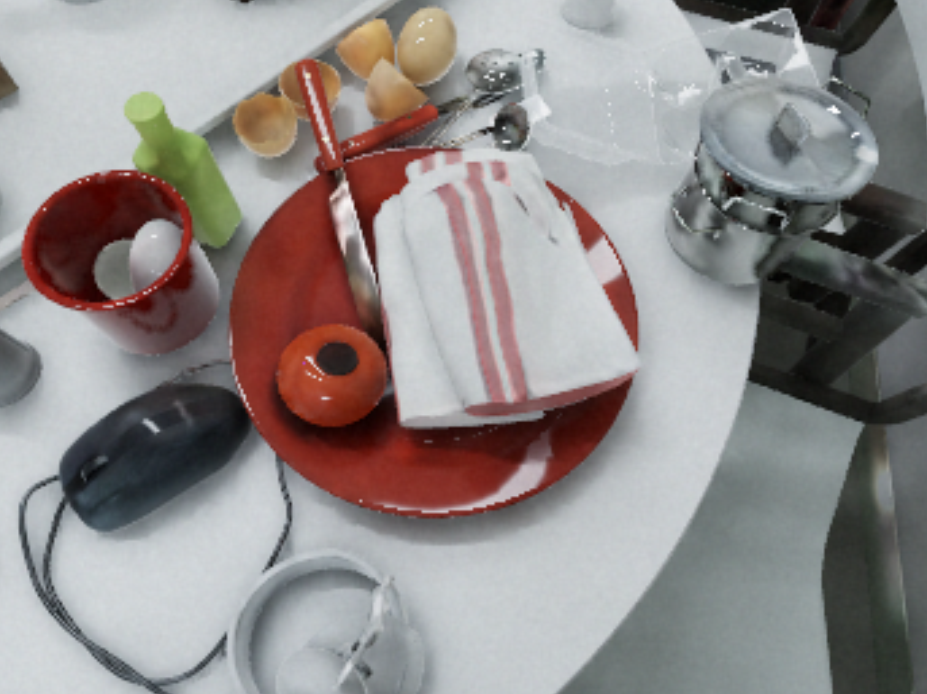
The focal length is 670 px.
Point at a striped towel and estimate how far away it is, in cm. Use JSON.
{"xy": [482, 236], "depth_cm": 37.5}
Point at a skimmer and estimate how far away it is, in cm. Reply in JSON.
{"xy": [474, 74], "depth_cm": 52.7}
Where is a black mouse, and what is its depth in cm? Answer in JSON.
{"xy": [128, 465], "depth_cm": 36.6}
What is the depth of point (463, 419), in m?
0.390
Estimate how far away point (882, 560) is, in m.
1.056
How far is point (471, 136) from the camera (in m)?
0.511
